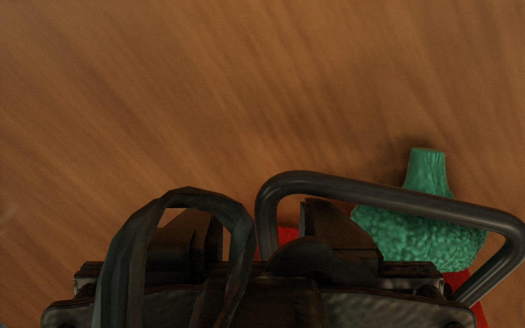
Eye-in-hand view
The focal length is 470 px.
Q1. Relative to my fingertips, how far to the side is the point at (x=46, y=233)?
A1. 11.6 centimetres to the left

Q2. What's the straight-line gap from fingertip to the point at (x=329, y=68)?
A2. 6.7 centimetres

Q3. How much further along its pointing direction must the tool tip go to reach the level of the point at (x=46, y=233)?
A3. 7.3 centimetres

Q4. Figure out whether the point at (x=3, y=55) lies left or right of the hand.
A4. left

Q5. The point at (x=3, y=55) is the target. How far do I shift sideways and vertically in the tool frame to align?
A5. 10.4 centimetres to the left; 6.2 centimetres up

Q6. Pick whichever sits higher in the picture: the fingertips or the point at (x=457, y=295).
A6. the fingertips

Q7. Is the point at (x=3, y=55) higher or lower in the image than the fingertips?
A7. higher

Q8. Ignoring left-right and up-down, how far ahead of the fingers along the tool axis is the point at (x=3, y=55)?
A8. 3.1 centimetres

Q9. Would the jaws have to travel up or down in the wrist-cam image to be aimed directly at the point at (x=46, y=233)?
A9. down

